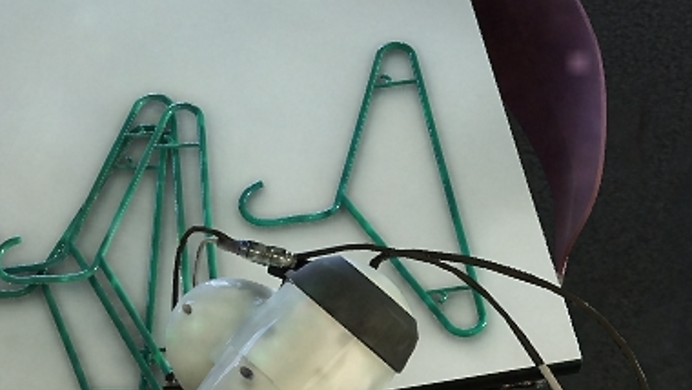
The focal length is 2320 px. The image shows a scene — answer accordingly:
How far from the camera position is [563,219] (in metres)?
2.750

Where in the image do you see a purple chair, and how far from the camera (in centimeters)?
(536, 66), 281.1 centimeters

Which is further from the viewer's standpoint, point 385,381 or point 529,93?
point 529,93

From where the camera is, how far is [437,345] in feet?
7.855

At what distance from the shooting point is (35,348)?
239.8 cm

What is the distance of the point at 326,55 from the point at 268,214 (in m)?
0.240

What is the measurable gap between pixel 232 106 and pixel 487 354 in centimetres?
43.8

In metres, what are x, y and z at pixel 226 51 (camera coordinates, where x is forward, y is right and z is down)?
(2.658, -0.137, -0.164)

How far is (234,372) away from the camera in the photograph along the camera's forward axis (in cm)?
165.2

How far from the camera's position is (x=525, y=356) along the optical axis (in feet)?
7.821

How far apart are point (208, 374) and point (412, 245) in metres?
0.817

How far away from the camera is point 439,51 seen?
2.655m

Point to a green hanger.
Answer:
(423, 90)

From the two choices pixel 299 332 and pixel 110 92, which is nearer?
pixel 299 332

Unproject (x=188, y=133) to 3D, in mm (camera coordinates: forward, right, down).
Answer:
(2580, -175, -68)

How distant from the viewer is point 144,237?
248.8cm

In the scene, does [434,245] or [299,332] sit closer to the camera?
[299,332]

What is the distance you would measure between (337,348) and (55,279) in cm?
83.2

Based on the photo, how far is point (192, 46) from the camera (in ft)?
8.741
